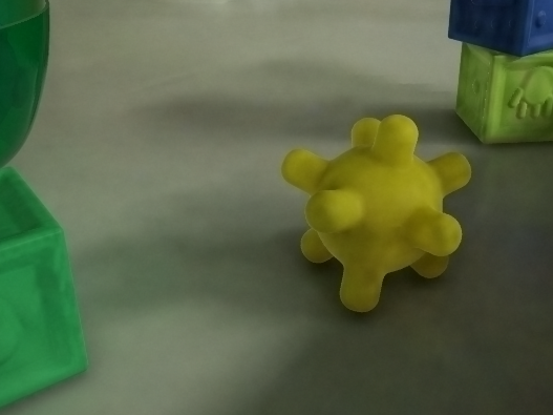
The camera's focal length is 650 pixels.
(1) Which one is more distant from the lens: the yellow toy seen at (365, 194) or the lime cube seen at (548, 89)?
Solution: the lime cube
(2) Which one is more distant from the lens: the blue cube seen at (494, 1) or point (454, 372)?
Solution: the blue cube seen at (494, 1)
(3) Which one is more distant from the lens: point (67, 291) or point (161, 276)?
Solution: point (161, 276)
(4) Which one is more distant from the lens: point (512, 57) or point (144, 258)?
Solution: point (512, 57)
(5) depth of point (483, 39)
Solution: 14.1 inches
(6) Estimate the distance that separates the blue cube seen at (494, 1) and the yellow toy seen at (365, 194).
Solution: 7.2 inches
